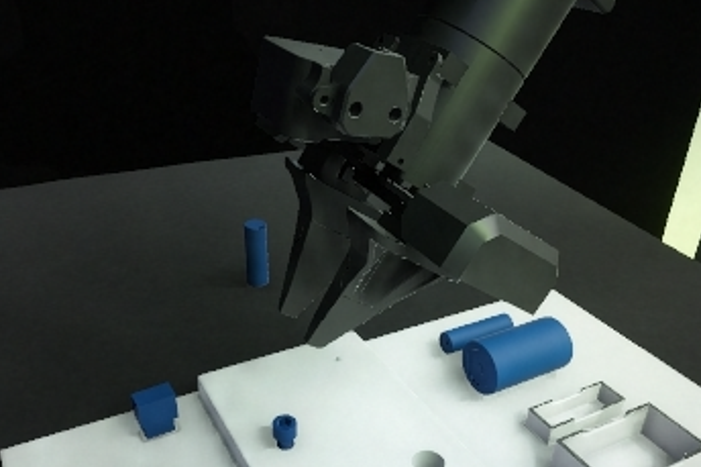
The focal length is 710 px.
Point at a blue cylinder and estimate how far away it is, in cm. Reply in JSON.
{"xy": [253, 272], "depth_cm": 53.1}
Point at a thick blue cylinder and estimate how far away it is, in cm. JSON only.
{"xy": [508, 368], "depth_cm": 40.4}
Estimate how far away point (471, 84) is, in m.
0.302
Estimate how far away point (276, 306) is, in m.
0.515
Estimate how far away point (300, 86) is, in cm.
27.2
